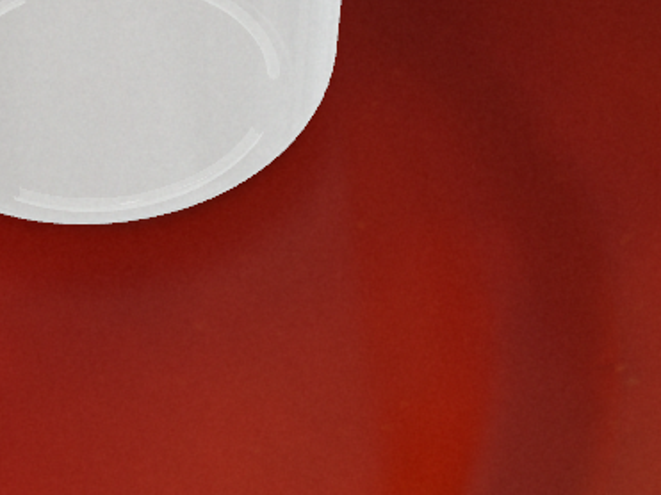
Out of the surface at (x=416, y=97) and the surface at (x=130, y=438), which one is the farther away?
A. the surface at (x=130, y=438)
B. the surface at (x=416, y=97)
B
Has the surface at (x=364, y=232) got more than 100 millimetres of space between it and the camera?
A. Yes
B. No
A
Tell me the distance between the surface at (x=537, y=371) and the surface at (x=364, y=232).
A. 17 millimetres
B. 34 millimetres
B
Not the pixel distance, the real one: how far is the surface at (x=403, y=218) from the surface at (x=501, y=146)?
18 millimetres
Please verify whether the lens is less than 380 millimetres from the surface at (x=403, y=218).
A. No
B. Yes
B
Find the depth of the surface at (x=216, y=444).
A. 149 millimetres
B. 268 millimetres
C. 83 millimetres
B
How far apart, point to point, are the surface at (x=216, y=444) and the surface at (x=130, y=438)?
A. 21 millimetres
B. 11 millimetres
B
